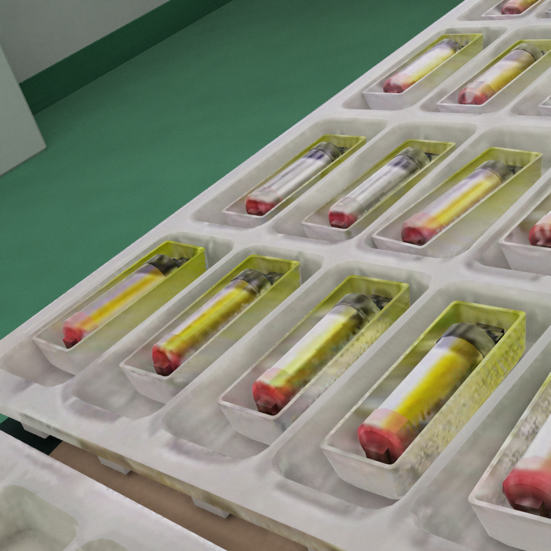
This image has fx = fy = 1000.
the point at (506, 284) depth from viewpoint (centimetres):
33.2
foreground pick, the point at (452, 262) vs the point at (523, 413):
point at (523, 413)
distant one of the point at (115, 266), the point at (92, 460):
point at (115, 266)
